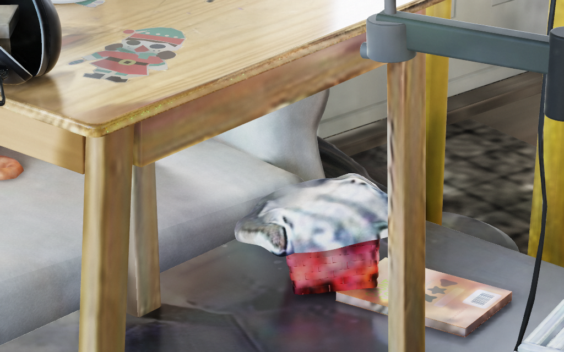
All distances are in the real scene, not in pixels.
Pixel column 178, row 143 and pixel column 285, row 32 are 0.6 ft apart.
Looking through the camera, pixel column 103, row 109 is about 6.9 ft away.
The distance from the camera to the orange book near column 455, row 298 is 9.7 ft.
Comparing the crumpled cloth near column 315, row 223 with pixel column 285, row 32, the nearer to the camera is pixel column 285, row 32.
